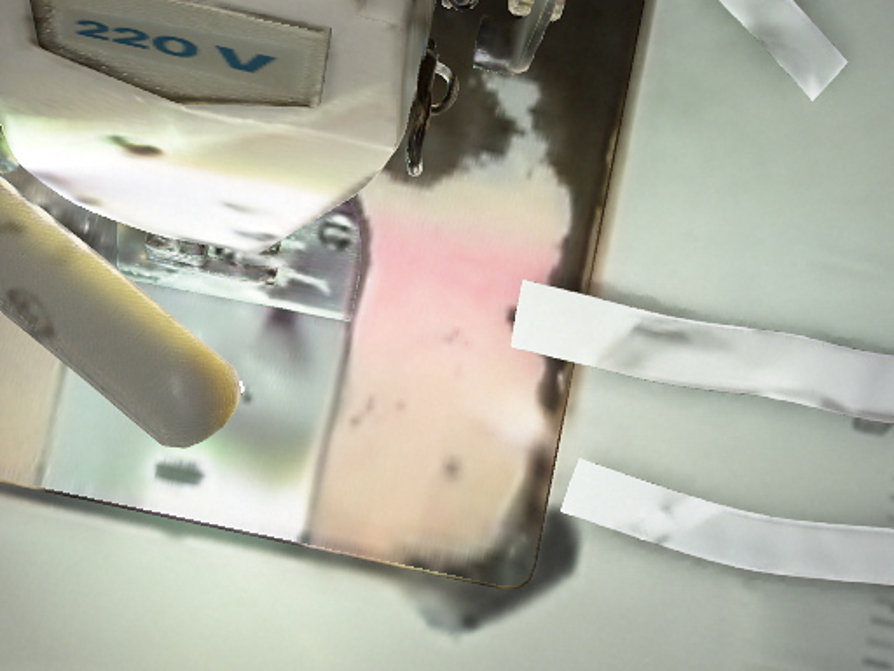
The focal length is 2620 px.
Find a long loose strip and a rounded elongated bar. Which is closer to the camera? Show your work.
Long loose strip: at (683, 346), depth ≈ 62.5 cm
Rounded elongated bar: at (196, 394), depth ≈ 50.9 cm
Comparison: 50.9 < 62.5
Closer to the camera: rounded elongated bar
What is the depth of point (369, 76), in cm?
44.4
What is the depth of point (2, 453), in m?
0.61
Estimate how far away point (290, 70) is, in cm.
44.5
